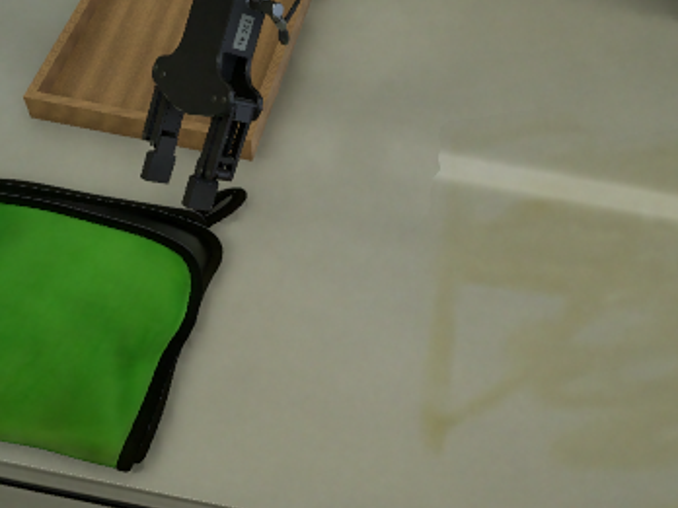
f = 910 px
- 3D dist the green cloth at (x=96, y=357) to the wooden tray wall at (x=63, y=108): 22.6 centimeters.
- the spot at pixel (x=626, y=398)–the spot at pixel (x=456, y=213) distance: 19.0 centimeters.
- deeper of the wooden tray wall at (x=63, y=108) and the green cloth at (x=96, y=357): The wooden tray wall.
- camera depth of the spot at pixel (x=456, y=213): 71.5 centimeters.
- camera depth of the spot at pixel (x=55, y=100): 73.3 centimeters.
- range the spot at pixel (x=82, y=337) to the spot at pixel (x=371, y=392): 20.2 centimeters.
